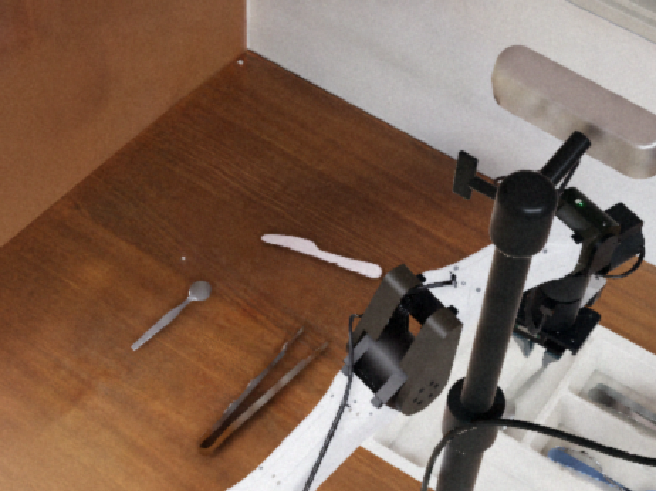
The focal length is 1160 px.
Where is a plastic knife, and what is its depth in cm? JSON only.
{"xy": [344, 261], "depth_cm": 159.9}
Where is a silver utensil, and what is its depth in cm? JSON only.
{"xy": [198, 288], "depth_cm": 152.9}
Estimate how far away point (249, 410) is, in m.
1.43
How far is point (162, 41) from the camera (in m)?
1.64
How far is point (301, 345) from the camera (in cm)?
151.5
